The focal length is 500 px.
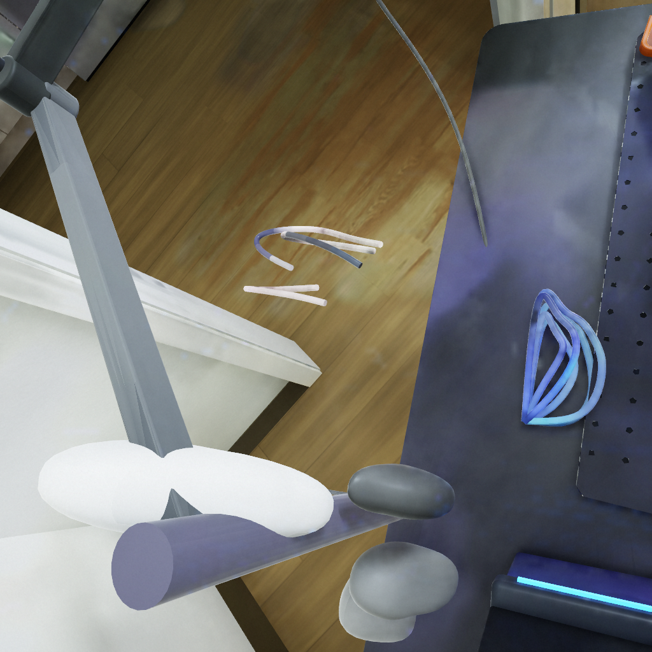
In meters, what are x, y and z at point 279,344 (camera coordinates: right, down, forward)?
(-0.117, 0.045, 1.243)

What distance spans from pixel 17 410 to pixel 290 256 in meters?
0.89

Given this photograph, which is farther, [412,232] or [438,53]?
[438,53]

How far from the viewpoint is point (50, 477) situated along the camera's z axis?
0.17 m

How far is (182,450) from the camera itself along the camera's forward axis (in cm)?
20.1

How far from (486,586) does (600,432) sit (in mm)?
171

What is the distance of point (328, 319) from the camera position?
1393 millimetres

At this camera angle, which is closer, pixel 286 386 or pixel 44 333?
pixel 44 333

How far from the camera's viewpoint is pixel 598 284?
1.544 feet

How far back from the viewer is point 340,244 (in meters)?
0.51

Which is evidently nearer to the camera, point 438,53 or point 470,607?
point 470,607

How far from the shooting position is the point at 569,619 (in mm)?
296

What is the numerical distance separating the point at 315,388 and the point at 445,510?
3.551 ft

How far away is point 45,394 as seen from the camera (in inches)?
30.43

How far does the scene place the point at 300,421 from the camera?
4.437ft

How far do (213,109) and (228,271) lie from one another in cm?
64.6

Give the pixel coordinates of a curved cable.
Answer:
(283,264)

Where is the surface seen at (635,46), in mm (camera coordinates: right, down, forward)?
(316, -285, 509)
